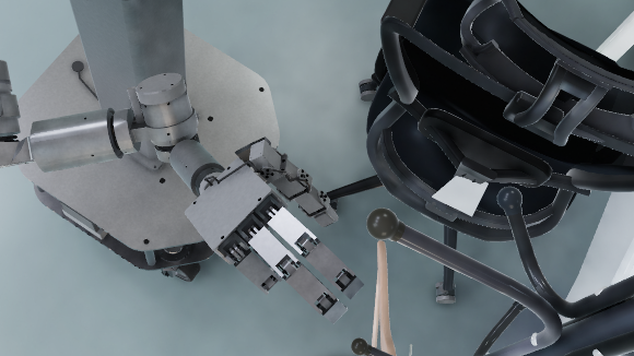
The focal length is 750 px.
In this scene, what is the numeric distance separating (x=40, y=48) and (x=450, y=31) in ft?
3.898

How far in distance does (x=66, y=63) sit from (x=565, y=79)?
1171mm

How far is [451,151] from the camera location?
1.499m

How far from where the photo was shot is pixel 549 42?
39.39 inches

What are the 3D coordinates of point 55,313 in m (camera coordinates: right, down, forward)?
(-0.678, 0.353, 1.917)

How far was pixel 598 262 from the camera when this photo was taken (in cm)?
247.8

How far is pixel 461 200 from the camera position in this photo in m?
1.582

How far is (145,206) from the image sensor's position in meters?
1.640

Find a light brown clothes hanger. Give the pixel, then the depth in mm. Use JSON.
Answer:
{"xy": [383, 294], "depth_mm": 1143}

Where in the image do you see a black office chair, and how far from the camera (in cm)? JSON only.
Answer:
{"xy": [470, 72], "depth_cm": 114.4}

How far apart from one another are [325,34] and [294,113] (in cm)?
29.1

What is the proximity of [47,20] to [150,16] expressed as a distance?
3.851 feet

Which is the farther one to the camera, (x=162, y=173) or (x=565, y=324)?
(x=162, y=173)

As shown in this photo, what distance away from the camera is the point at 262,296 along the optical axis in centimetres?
201.1

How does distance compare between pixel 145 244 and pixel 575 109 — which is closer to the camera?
pixel 575 109

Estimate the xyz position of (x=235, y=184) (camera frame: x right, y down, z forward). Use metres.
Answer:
(-0.096, 0.007, 0.879)

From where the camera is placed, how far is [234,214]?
84.4 centimetres

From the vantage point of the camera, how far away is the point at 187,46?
5.889ft

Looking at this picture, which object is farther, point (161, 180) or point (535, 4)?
point (535, 4)
